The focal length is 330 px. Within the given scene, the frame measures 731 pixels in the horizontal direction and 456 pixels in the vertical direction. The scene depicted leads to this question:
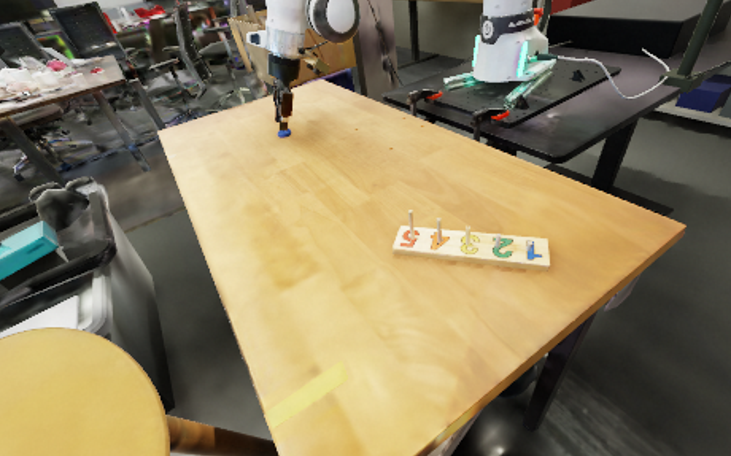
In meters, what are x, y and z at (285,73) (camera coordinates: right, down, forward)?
(-0.189, -0.362, 0.818)

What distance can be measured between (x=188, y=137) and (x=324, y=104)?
423mm

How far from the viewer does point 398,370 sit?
0.364m

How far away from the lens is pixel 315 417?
341mm

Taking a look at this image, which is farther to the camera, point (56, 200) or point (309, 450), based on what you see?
point (56, 200)

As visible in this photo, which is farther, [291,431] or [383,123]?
[383,123]

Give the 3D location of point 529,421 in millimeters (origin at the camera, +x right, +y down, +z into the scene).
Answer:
(474, 561, 924)

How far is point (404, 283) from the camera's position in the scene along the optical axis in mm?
460

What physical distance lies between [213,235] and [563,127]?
29.78 inches

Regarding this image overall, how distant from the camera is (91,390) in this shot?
367 mm

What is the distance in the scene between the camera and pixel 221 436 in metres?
0.530

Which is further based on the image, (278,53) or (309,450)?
(278,53)

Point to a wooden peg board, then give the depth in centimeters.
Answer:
(413, 243), 50.2 centimeters

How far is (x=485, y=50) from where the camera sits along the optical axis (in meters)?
0.846

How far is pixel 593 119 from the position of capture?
2.417 ft

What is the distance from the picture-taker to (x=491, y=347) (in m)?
0.368

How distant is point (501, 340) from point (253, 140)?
32.16 inches

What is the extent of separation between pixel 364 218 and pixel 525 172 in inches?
12.46
